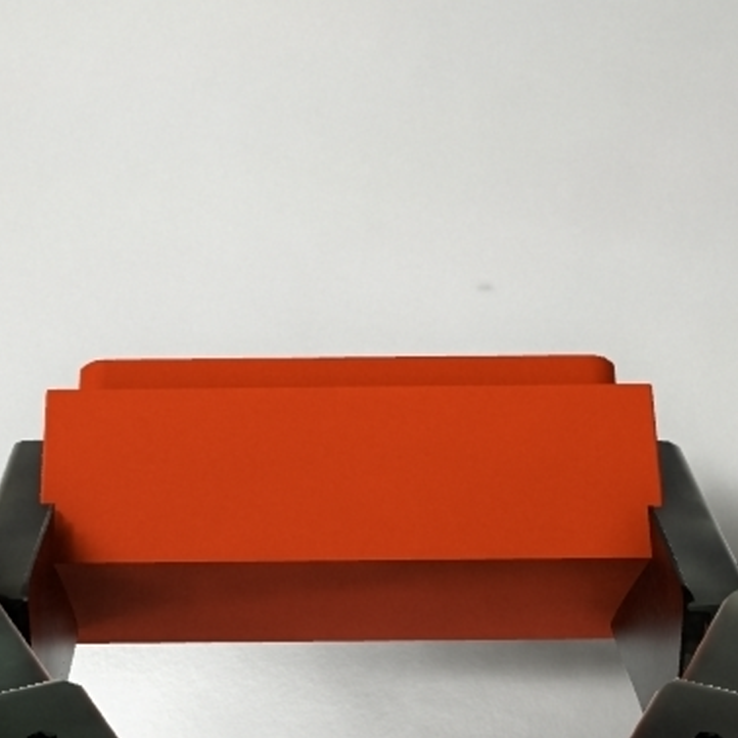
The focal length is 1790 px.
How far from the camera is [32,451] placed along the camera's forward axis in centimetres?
19.4

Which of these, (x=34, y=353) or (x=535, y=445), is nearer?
(x=535, y=445)

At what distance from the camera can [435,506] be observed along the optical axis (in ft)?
0.603

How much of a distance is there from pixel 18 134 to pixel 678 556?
0.154 m

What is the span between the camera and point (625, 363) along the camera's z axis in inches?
10.45

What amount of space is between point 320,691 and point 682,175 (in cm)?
9.4

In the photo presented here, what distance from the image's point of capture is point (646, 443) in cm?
18.7

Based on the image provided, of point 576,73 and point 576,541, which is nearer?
point 576,541

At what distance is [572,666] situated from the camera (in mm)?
256

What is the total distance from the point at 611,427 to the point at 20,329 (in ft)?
0.404

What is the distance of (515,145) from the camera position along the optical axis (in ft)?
0.906

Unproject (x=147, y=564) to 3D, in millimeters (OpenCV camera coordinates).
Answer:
(-22, 20, 181)

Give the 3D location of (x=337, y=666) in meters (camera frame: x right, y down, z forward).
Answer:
(-0.005, 0.043, 0.261)

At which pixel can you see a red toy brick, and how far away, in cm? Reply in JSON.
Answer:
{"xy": [265, 464], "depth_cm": 18.5}

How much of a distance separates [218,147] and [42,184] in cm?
2.9

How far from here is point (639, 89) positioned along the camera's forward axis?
0.904 ft

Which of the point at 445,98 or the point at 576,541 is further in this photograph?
the point at 445,98

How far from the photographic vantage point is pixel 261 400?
0.616 feet
